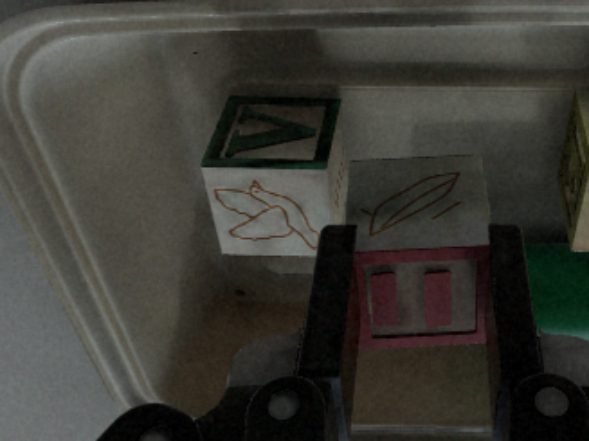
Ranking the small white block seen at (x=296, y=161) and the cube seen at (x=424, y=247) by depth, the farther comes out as the small white block.
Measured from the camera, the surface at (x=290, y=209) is 0.181 metres away.
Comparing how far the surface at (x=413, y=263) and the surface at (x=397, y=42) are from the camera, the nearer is the surface at (x=413, y=263).
